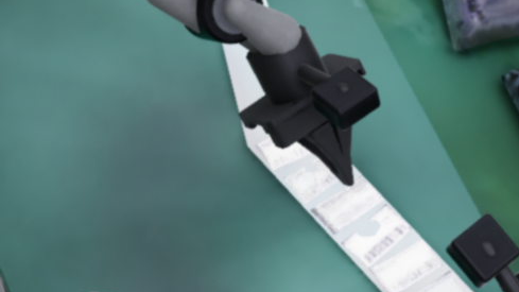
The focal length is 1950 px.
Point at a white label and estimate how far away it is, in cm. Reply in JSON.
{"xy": [329, 215], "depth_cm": 173.4}
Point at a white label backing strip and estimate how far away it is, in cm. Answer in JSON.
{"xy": [363, 227], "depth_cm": 173.0}
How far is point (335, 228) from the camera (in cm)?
172.7
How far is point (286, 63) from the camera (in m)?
1.639
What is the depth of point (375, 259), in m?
1.712
